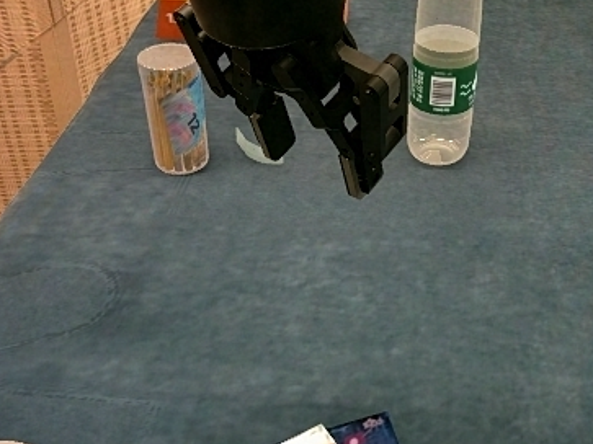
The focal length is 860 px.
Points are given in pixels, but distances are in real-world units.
As the crow flies, pixel column 33, row 36 to pixel column 20, row 160 is 0.29 m.
As the crow flies, pixel column 347, row 33 to pixel column 234, row 80 is 0.08 m.
As the crow flies, pixel column 273, row 56 to pixel column 10, row 119 is 1.52 m.
The camera's distance to pixel column 10, row 119 comes out to 1.84 m.
Between pixel column 273, row 56 and pixel column 20, row 160, the one closer to the camera is pixel column 273, row 56.
Pixel column 347, row 33 is at a depth of 0.41 m.
Measured from the camera, pixel column 234, row 80 is 0.47 m away.
The camera is separated from pixel column 44, row 95 by 1.81 m.
